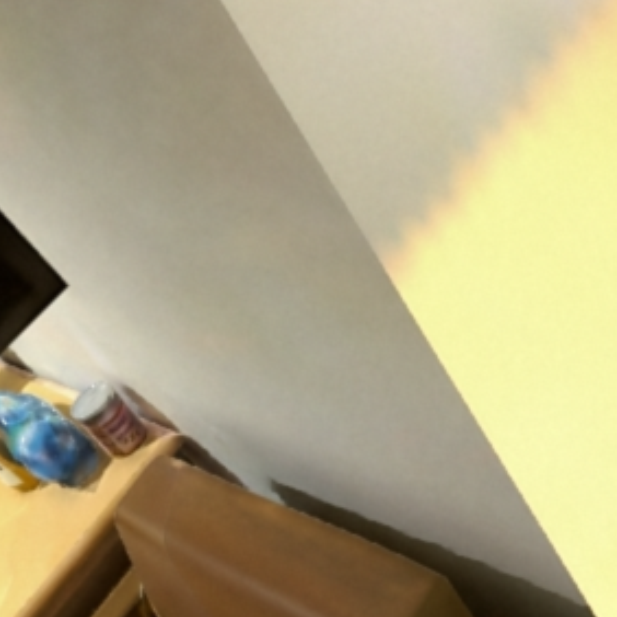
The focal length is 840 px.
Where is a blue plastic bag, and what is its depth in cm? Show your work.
Pixel: (29, 436)
Edge pixels: (10, 450), (53, 407)
Apparent span = sqrt((53 - 10)^2 + (450 - 407)^2) = 61 px
Physical span: about 11.5 cm
Depth = focal length * physical span / apparent span = 840 * 11.5 / 61 = 158.4 cm
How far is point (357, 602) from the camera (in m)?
0.927
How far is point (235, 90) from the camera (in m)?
0.576
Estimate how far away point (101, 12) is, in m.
0.600
